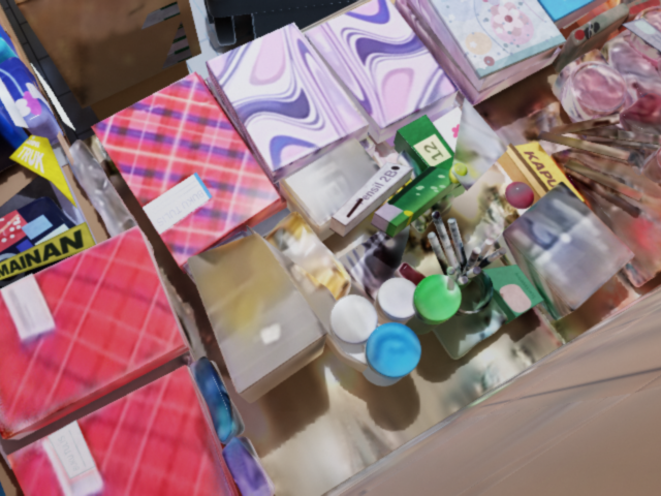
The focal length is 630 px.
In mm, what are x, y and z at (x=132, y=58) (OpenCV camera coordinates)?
(-421, -403, 1330)

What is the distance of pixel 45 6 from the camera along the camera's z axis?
1.095 m

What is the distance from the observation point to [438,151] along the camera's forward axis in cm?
96.8

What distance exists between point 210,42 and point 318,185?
1.298 m

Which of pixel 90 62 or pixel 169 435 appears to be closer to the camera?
pixel 169 435

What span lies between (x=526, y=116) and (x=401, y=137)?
240 mm

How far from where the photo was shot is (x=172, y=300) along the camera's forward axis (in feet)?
3.088

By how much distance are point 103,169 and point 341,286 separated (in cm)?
43.3

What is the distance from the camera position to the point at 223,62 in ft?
3.147

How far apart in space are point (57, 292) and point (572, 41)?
87.3 centimetres

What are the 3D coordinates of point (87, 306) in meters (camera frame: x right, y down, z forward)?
(-0.326, 0.078, 0.838)

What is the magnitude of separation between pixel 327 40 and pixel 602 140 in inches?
18.25

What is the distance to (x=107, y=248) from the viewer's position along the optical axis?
2.825 feet

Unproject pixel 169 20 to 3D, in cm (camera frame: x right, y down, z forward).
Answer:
(-33.0, -46.8, 128.6)

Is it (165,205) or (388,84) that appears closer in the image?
(165,205)

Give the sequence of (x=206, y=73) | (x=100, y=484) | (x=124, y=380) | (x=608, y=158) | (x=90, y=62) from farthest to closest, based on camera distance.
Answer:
(x=206, y=73), (x=90, y=62), (x=608, y=158), (x=124, y=380), (x=100, y=484)

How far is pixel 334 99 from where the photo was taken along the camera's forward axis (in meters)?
0.951

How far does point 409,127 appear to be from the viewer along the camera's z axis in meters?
0.981

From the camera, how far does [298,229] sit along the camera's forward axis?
3.021ft

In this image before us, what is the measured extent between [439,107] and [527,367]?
433 millimetres

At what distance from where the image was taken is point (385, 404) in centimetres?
90.7

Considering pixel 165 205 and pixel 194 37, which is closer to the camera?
pixel 165 205

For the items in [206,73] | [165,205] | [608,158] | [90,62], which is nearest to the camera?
[165,205]
